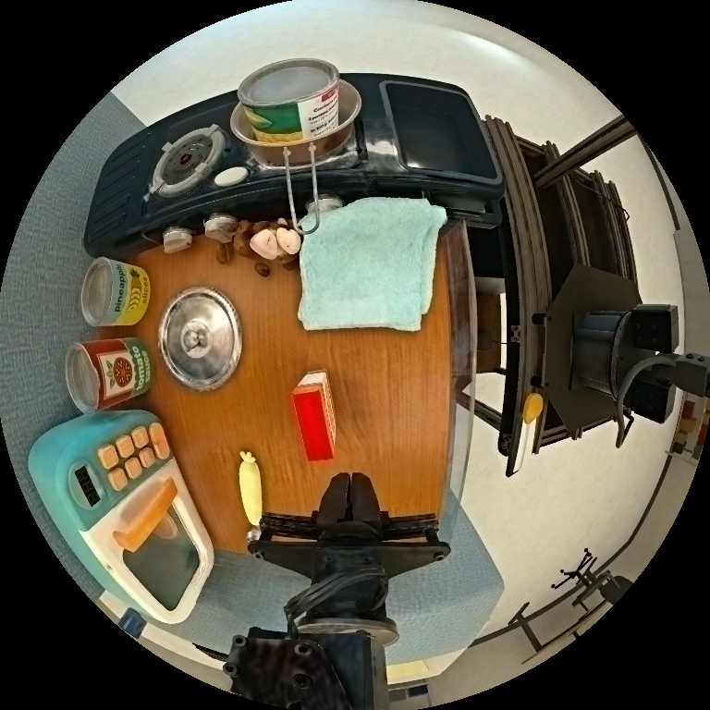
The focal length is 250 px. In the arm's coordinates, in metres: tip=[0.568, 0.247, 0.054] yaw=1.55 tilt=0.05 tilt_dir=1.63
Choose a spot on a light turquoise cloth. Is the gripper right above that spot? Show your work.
Light turquoise cloth: at (361, 264)
Going straight down, the gripper lands at: (349, 446)
Offset right in the picture: about 0.009 m
Offset up in the picture: about 0.159 m
Picture right, in the arm's axes = (cos(yaw), sin(yaw)) = (cos(1.55), sin(1.55)) = (0.021, 1.000)
Picture up, in the arm's axes = (-sin(yaw), cos(yaw)) = (-1.000, 0.021)
Move = offset right * picture right + offset up * picture up = 0.009 * (0.021, 1.000) + 0.159 * (-1.000, 0.021) = (-0.159, 0.012) m
Target = tip + move = (0.568, 0.247) + (-0.159, 0.012) = (0.409, 0.259) m
Distance to move = sqrt((-0.159)^2 + 0.012^2) = 0.159 m
Lined up (within 0.02 m)? 0.159 >= 0.02, so no
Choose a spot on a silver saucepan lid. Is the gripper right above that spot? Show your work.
Silver saucepan lid: at (186, 328)
Going straight down, the gripper lands at: (349, 446)
Offset right in the picture: about -0.156 m
Offset up in the picture: about 0.112 m
Picture right, in the arm's axes = (cos(yaw), sin(yaw)) = (cos(1.55), sin(1.55)) = (0.021, 1.000)
Picture up, in the arm's axes = (-sin(yaw), cos(yaw)) = (-1.000, 0.021)
Move = offset right * picture right + offset up * picture up = -0.156 * (0.021, 1.000) + 0.112 * (-1.000, 0.021) = (-0.115, -0.154) m
Target = tip + move = (0.568, 0.247) + (-0.115, -0.154) = (0.453, 0.093) m
Distance to move = sqrt((-0.115)^2 + (-0.154)^2) = 0.192 m
Lined up (within 0.02 m)? 0.192 >= 0.02, so no
